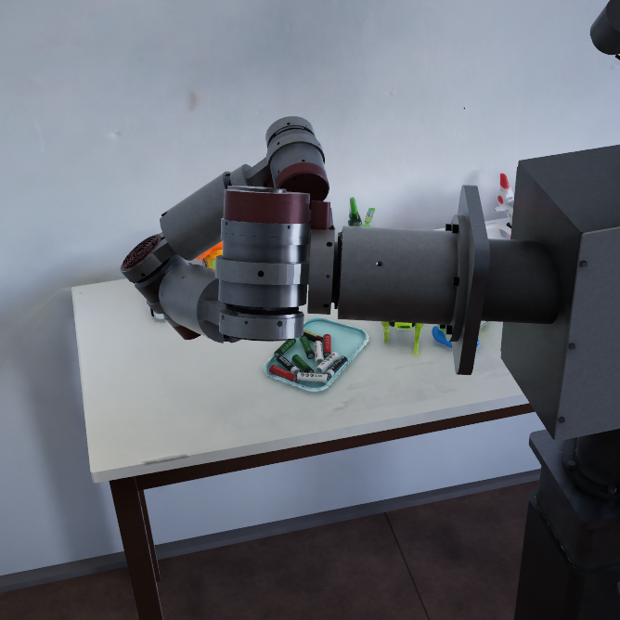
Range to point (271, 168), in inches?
Approx. 50.6 inches
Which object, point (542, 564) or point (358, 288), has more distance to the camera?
Point (542, 564)
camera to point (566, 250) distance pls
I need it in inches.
Approx. 41.9 inches
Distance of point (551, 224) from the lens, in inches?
Approx. 42.9 inches
